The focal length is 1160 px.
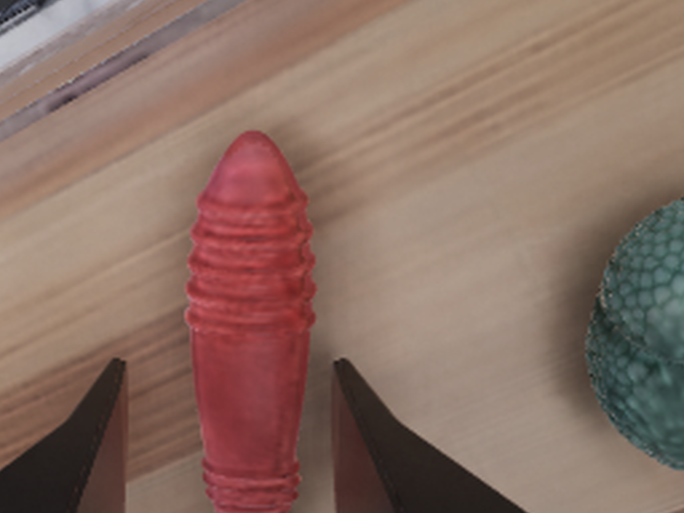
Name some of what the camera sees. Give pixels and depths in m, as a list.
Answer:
- spoon [260,423]: 0.208 m

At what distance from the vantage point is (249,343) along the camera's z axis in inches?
7.87

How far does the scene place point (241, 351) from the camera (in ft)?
0.658

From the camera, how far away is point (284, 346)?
7.92 inches

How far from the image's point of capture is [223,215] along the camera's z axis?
19.1 cm

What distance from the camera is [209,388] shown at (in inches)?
8.07

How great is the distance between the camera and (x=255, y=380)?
203 mm
